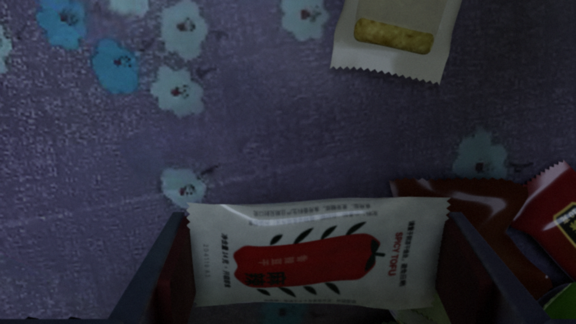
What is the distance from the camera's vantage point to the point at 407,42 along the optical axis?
0.240m

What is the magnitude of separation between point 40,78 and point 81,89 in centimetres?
1.6

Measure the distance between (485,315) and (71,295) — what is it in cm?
19.6

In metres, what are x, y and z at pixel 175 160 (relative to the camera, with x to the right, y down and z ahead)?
(-0.046, -0.001, 0.269)

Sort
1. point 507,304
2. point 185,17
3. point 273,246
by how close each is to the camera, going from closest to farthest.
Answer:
point 507,304, point 273,246, point 185,17

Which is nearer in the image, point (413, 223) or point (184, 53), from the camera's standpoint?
point (413, 223)

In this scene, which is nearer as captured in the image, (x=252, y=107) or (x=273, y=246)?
(x=273, y=246)

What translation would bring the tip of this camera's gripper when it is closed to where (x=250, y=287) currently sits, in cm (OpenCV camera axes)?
(-1.9, 1.0, -0.4)

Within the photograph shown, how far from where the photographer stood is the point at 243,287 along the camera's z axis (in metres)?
0.191

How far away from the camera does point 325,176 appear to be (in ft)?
0.891

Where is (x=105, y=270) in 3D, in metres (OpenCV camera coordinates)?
(-0.079, 0.047, 0.285)

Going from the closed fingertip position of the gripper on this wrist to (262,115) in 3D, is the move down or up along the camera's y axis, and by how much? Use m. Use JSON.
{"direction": "up", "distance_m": 0.045}

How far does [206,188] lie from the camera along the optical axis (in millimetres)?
274

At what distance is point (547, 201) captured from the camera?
0.268m

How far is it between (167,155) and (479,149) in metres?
0.127

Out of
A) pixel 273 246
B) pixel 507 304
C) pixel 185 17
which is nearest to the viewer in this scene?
pixel 507 304

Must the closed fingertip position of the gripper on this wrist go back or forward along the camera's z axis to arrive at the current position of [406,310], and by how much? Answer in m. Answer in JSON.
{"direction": "forward", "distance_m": 0.058}

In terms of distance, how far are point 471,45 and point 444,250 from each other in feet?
0.331

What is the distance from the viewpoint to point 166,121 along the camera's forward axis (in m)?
0.263

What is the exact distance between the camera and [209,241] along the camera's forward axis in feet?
0.601

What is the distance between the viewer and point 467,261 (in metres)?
0.162

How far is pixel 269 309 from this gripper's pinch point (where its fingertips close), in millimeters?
108

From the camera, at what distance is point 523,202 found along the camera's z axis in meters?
0.262

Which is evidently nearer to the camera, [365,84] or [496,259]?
[496,259]

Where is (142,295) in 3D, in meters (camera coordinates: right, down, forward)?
(-0.032, 0.029, 0.144)

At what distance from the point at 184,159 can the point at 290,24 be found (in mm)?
70

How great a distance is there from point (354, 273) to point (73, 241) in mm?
141
